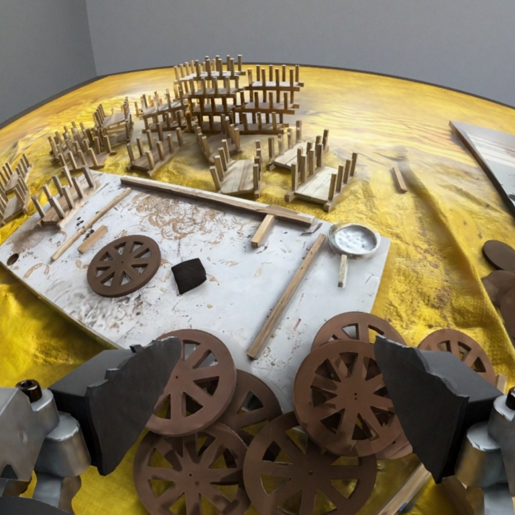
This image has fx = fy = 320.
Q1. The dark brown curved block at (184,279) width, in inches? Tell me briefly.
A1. 1.8 inches wide.

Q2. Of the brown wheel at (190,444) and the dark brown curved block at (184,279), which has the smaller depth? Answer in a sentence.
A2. The brown wheel is nearer the lens.

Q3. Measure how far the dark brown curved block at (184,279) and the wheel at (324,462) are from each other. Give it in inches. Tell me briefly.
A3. Estimated: 11.6 inches.

